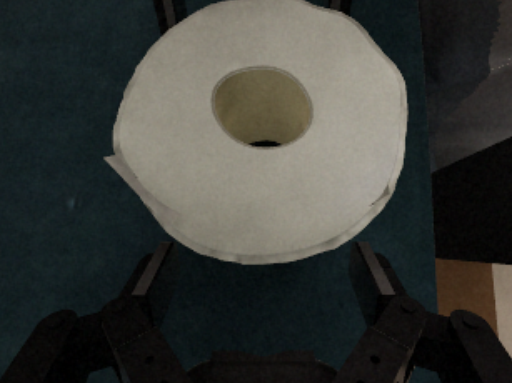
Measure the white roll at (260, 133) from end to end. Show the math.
Physical size ≈ 12.5 cm
Edge pixels: (158, 221), (371, 40)
Apparent size = √((371 - 158)² + (221 - 40)²) = 280 px
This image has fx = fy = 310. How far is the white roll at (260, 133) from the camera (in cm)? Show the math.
Distance from the camera = focal length × physical size / apparent size = 310 × 12.5 / 280 = 13.8 cm
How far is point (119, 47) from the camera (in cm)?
25.8
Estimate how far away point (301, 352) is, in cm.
9.4
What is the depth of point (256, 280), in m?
0.211
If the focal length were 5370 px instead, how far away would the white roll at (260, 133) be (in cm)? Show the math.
Distance from the camera = focal length × physical size / apparent size = 5370 × 12.5 / 280 = 239.7 cm
